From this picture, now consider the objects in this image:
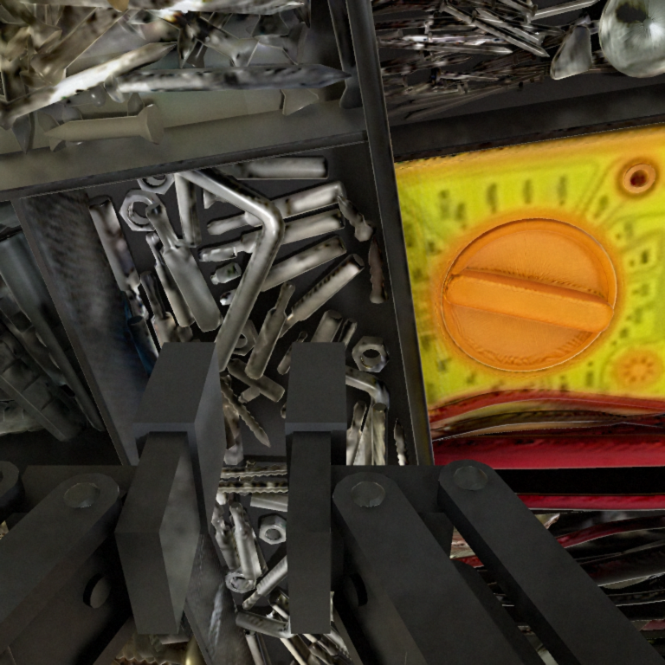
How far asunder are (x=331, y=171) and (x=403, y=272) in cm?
2.9

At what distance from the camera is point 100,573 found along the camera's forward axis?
0.224 feet

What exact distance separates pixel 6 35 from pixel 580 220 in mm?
109

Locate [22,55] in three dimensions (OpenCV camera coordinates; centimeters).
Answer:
(-4.9, -4.3, 10.8)

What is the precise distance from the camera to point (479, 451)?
17.5 centimetres

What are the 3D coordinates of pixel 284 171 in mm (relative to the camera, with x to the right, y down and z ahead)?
(-8, -27, 117)

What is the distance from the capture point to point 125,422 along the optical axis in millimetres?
129

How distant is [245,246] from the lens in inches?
4.89

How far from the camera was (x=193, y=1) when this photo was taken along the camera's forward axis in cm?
9.8

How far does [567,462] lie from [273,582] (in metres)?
0.078

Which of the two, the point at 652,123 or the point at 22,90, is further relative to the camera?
the point at 652,123

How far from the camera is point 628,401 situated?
0.535 feet

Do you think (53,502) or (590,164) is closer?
(53,502)

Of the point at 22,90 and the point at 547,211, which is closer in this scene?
the point at 22,90

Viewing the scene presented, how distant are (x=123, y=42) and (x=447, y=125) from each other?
70 mm

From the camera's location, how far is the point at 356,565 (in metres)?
0.068

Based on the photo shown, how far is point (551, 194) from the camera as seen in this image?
14.0 cm
